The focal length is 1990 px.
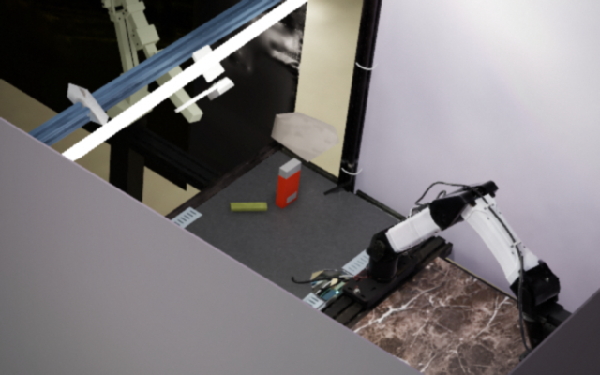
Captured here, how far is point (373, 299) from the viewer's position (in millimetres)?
4325

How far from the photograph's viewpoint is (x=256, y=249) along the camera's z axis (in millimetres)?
4435

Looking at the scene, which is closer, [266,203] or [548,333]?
[548,333]

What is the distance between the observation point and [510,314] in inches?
171.51

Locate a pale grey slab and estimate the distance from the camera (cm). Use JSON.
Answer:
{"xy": [296, 135], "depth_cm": 467.2}

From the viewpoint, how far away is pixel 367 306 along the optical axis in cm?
432.6

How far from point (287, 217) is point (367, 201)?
0.697 feet

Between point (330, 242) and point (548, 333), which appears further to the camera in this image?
point (330, 242)

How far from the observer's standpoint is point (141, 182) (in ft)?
16.046

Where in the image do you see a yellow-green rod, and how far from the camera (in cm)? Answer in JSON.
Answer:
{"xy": [245, 206], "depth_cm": 452.7}

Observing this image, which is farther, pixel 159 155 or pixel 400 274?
pixel 159 155

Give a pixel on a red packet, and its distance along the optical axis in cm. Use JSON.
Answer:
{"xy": [287, 195], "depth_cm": 453.7}

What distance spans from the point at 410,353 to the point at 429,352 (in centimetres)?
4.4

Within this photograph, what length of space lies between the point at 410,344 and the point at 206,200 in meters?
0.622

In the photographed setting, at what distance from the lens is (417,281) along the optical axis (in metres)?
4.410

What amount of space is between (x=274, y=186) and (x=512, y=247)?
2.689 ft

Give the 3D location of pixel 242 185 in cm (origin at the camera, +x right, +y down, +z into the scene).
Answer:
(-13.4, -0.5, 460.4)

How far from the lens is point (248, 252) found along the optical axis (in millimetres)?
4425

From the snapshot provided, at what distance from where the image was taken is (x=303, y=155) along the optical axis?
467.9cm

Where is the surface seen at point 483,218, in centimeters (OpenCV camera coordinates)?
(36.7, 6.3, 398.2)
